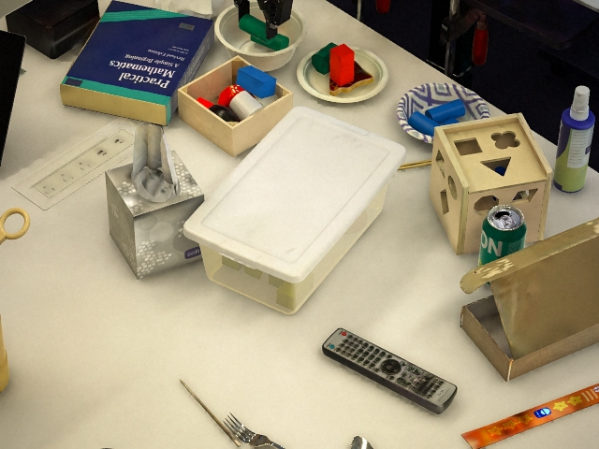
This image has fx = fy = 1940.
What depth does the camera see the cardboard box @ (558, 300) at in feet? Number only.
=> 9.0
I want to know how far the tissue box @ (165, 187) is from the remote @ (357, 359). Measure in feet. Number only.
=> 1.3
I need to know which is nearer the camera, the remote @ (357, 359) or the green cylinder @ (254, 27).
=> remote
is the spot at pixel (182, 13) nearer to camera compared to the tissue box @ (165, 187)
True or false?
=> False
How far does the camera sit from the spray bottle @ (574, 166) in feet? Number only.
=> 9.8
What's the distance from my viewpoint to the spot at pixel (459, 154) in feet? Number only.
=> 9.5
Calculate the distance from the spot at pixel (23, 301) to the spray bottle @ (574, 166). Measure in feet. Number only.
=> 2.8
